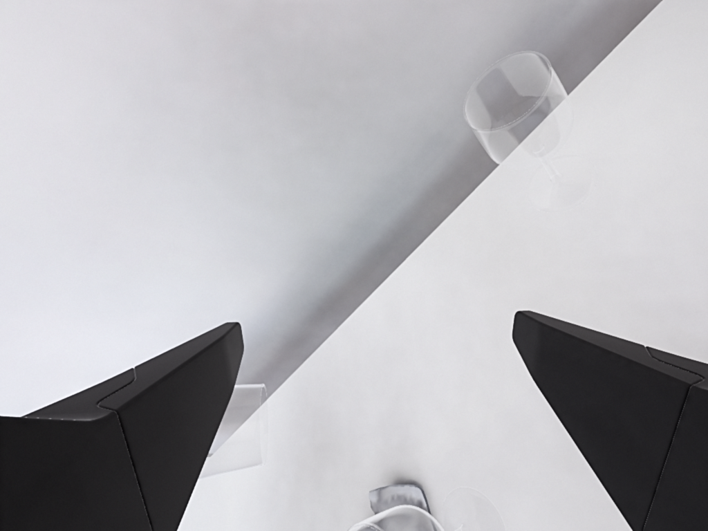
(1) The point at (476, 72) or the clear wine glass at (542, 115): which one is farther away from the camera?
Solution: The point at (476, 72).
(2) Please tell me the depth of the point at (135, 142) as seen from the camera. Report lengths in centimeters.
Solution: 38.3 centimetres.
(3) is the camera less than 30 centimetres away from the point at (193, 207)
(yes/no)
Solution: No.
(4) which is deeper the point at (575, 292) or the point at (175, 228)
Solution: The point at (175, 228).
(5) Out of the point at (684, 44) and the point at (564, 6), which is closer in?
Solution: The point at (684, 44).
